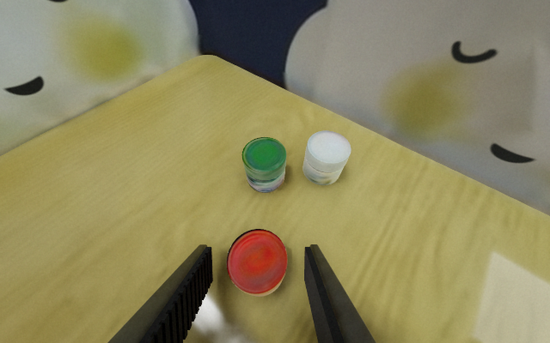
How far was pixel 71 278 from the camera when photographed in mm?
135

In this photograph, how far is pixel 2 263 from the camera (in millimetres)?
140

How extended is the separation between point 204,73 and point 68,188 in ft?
0.62

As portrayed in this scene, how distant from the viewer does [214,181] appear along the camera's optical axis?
177 mm

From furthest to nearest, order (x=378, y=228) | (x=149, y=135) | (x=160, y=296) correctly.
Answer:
(x=149, y=135) → (x=378, y=228) → (x=160, y=296)

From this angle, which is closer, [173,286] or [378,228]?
[173,286]

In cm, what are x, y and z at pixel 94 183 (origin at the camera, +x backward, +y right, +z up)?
(-17.5, -15.4, -1.1)

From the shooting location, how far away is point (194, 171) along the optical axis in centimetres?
18.2

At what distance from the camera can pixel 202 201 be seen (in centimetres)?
16.7

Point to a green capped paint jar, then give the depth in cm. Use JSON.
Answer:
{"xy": [267, 187], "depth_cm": 16.2}

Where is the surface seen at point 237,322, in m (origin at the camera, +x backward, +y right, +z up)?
(-0.122, -0.022, -0.091)

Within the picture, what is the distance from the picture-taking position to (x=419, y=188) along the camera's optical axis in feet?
0.57

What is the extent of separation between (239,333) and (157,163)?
0.15 m

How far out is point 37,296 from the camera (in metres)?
0.13

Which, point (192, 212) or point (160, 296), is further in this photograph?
point (192, 212)

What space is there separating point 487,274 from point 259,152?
0.18 meters

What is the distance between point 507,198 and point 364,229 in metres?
0.13

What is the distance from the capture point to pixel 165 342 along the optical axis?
0.07 m

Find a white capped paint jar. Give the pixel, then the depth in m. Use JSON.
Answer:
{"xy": [319, 176], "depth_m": 0.164}
